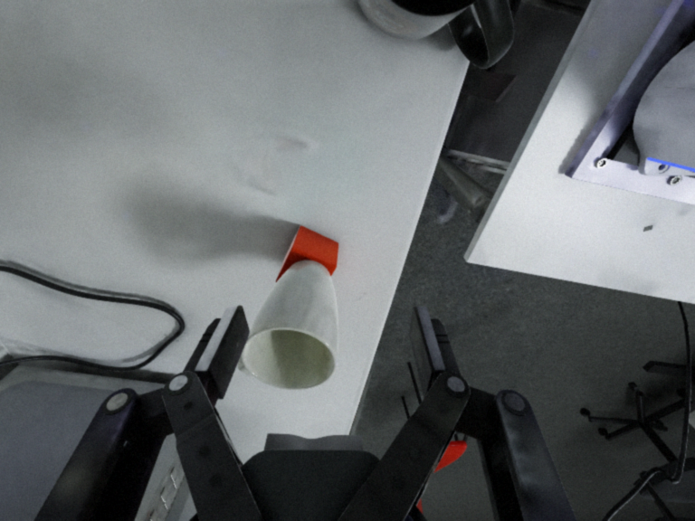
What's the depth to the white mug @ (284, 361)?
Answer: 241 mm
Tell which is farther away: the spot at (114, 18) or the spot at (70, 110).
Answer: The spot at (70, 110)
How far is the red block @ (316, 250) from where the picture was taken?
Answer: 288 mm
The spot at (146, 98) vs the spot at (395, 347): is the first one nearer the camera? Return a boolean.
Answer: True
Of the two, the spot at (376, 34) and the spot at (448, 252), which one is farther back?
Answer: The spot at (448, 252)
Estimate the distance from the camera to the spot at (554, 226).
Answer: 471 mm
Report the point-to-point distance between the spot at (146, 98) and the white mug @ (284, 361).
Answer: 264 mm
